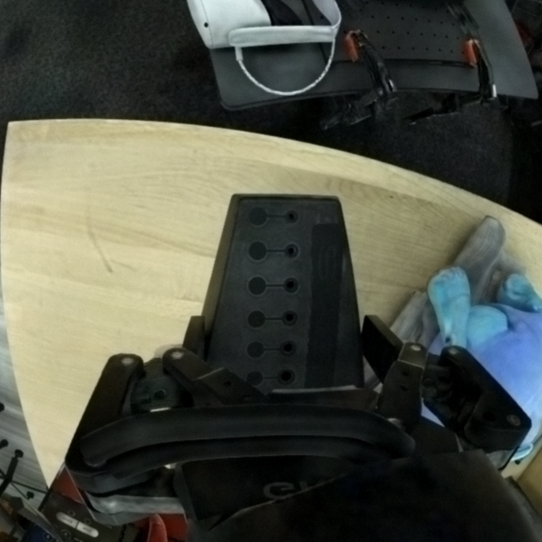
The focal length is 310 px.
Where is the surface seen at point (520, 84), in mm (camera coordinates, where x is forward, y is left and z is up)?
(359, -470, 322)

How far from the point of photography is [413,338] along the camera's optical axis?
28.1 cm

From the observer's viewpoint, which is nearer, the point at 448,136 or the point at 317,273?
the point at 317,273

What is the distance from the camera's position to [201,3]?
219 millimetres

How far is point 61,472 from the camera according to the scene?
0.813 feet

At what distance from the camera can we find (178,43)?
0.894 meters

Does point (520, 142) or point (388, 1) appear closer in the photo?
point (388, 1)

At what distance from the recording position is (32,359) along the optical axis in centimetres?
26.2

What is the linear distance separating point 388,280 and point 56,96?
1.320 m

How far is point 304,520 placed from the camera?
0.109 feet

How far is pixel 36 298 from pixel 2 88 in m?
1.363

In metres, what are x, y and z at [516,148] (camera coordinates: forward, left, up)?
(1.171, -1.315, 0.608)

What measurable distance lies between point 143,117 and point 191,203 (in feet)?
3.142

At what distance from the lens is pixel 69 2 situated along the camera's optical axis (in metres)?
0.745

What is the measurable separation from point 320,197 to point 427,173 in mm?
1242

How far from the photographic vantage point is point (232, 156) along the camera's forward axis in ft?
0.777

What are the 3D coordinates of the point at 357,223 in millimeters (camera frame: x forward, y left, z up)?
(263, -77, 41)

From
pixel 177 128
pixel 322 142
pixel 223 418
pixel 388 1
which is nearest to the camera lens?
pixel 223 418

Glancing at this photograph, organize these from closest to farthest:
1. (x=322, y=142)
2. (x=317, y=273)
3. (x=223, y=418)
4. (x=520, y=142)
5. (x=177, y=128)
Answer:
(x=223, y=418)
(x=317, y=273)
(x=177, y=128)
(x=322, y=142)
(x=520, y=142)

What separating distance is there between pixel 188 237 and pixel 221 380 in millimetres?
181

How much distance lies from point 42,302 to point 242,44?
0.346m

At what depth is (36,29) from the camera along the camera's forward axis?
2.465 ft

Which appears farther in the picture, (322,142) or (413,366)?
(322,142)
